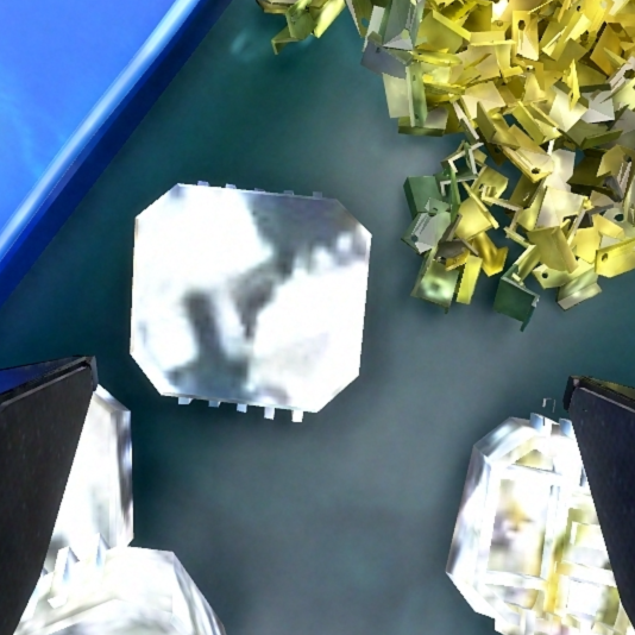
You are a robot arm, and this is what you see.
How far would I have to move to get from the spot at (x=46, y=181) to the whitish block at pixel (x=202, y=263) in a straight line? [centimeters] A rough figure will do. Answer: 3
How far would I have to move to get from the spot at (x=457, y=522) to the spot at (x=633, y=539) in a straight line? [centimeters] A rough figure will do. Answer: 6
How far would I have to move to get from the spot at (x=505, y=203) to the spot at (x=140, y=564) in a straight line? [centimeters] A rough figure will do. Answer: 10
